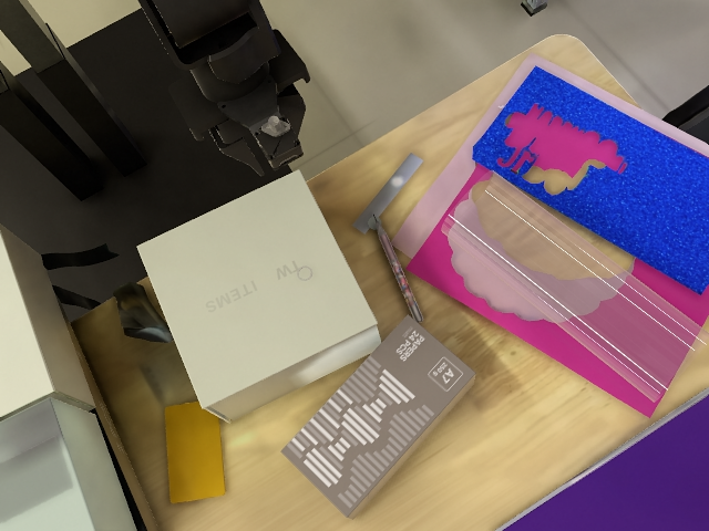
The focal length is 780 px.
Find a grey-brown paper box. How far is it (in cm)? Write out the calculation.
Location: (388, 395)
Opposite edges: (315, 486), (445, 347)
Apparent size = sqrt((445 - 315)^2 + (486 - 347)^2) = 190 px
Physical size ≈ 18.9 cm
Distance from the camera = focal length * physical size / apparent size = 780 * 18.9 / 190 = 77.6 cm
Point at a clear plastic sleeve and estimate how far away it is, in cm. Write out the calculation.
Location: (489, 235)
Opposite edges: (464, 194), (684, 370)
Apparent size = sqrt((684 - 464)^2 + (370 - 194)^2) = 282 px
Physical size ≈ 28.5 cm
Distance from the camera = focal length * physical size / apparent size = 780 * 28.5 / 282 = 78.8 cm
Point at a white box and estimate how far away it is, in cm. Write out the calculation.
Location: (230, 303)
Opposite edges: (196, 218), (284, 395)
Apparent size = sqrt((284 - 196)^2 + (395 - 218)^2) = 198 px
Physical size ≈ 21.1 cm
Distance from the camera = focal length * physical size / apparent size = 780 * 21.1 / 198 = 83.1 cm
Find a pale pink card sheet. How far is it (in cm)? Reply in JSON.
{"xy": [452, 184], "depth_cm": 92.0}
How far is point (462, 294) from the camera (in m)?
0.870
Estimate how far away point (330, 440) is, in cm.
78.0
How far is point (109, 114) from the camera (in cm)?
133.5
